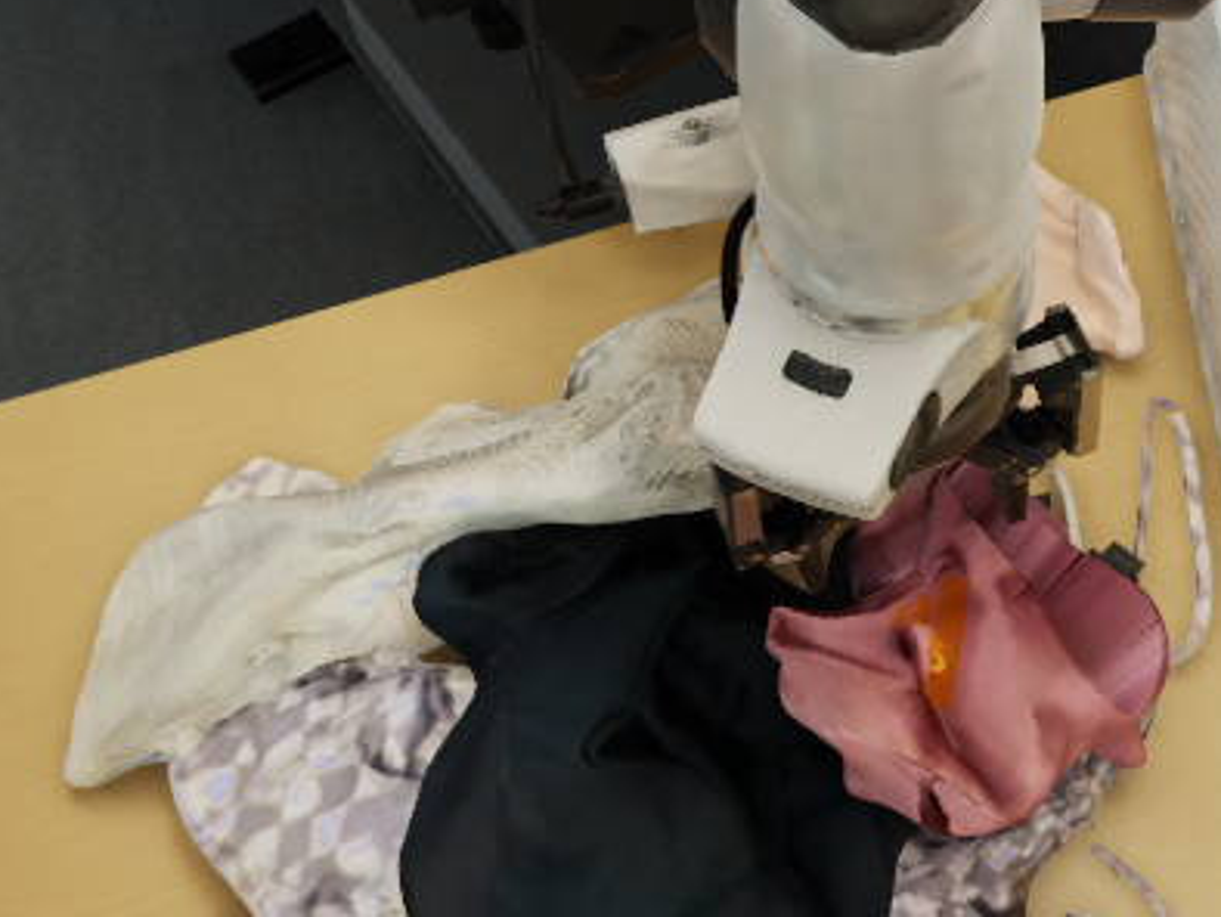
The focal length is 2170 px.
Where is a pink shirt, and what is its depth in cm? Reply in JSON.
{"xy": [962, 698], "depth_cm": 84.5}
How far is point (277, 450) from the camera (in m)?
1.043
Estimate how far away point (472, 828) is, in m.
0.829
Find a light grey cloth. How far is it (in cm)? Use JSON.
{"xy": [246, 618], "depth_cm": 92.3}
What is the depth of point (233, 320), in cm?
198.8
